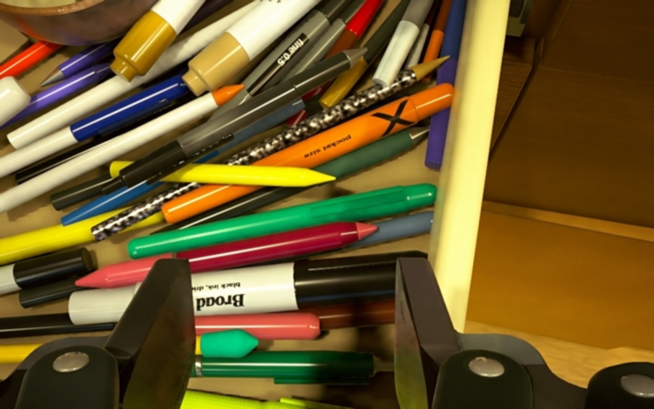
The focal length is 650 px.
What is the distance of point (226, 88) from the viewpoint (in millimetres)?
284

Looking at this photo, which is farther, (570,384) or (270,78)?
(270,78)

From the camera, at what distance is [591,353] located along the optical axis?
118.3cm

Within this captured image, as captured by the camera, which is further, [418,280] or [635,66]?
[635,66]

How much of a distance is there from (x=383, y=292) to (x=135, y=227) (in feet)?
0.372

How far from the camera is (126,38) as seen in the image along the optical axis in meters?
0.278

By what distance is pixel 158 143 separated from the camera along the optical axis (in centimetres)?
30.4

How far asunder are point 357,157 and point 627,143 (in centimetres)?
18.7

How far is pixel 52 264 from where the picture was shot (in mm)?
279

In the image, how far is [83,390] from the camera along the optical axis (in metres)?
0.081

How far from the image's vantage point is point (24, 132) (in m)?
0.286

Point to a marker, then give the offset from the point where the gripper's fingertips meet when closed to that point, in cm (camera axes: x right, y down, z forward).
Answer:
[162,23], offset (-6.5, -9.7, 14.5)

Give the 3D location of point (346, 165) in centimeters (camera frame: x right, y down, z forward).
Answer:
(0.9, -1.7, 28.3)

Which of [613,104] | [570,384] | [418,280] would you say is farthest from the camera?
[613,104]

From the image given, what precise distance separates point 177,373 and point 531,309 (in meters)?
0.888

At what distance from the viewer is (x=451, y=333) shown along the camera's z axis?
0.325 feet

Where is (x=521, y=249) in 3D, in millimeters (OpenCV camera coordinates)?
(187, 43, 621)

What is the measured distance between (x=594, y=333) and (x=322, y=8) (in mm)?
889
